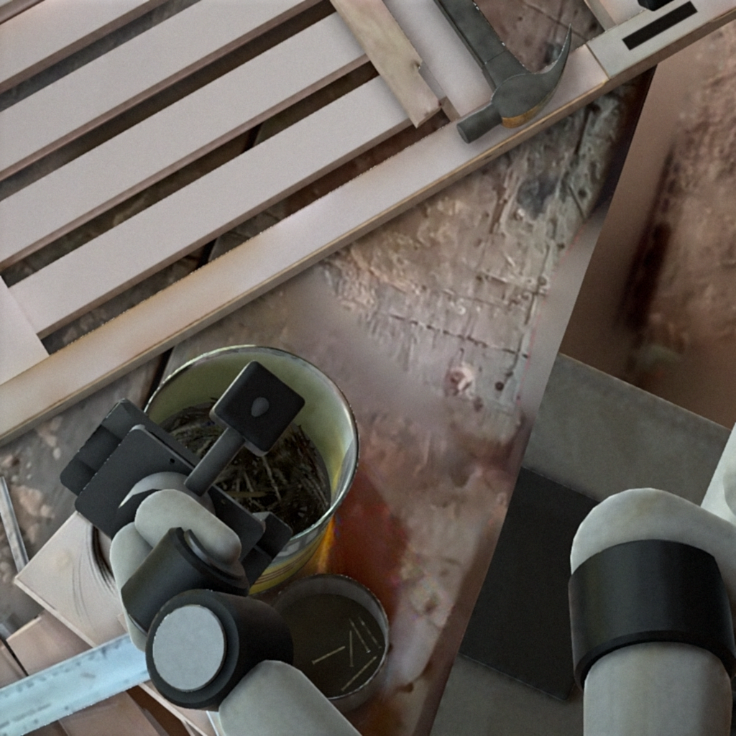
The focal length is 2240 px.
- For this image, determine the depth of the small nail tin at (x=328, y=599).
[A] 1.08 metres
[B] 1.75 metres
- B
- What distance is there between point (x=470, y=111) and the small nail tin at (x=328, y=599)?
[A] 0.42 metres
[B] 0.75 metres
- A
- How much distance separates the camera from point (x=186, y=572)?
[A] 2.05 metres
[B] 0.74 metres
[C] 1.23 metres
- C
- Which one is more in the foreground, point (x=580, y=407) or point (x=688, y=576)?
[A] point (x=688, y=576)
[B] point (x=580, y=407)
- A
